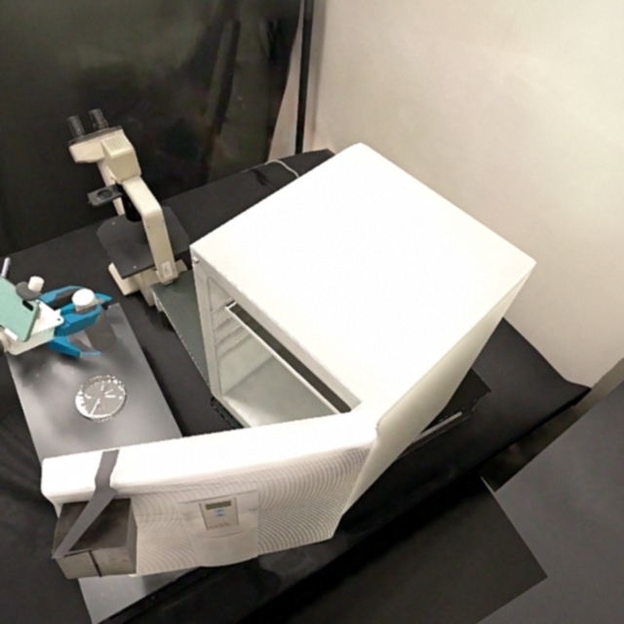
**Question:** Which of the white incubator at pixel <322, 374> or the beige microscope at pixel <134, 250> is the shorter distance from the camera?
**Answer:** white incubator

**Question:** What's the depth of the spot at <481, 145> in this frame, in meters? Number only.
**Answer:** 1.32

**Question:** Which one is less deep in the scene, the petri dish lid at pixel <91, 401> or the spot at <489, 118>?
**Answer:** petri dish lid at pixel <91, 401>

